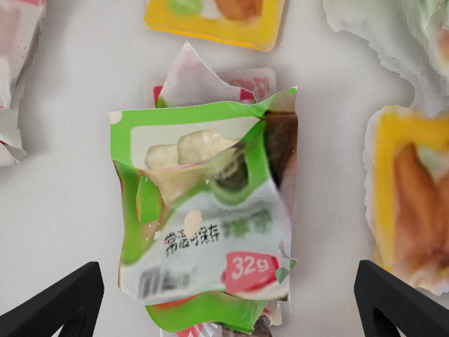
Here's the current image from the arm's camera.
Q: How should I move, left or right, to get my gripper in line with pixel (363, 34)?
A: right
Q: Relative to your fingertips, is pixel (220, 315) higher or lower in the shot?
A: lower
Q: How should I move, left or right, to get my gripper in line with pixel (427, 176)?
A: right
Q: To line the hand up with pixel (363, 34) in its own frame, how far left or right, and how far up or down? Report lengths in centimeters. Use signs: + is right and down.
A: (7, -7)
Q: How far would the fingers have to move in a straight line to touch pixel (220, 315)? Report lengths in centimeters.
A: 6
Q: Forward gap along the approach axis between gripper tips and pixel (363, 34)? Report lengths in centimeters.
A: 11
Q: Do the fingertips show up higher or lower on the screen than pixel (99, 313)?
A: higher
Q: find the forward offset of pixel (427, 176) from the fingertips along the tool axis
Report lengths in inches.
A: 3
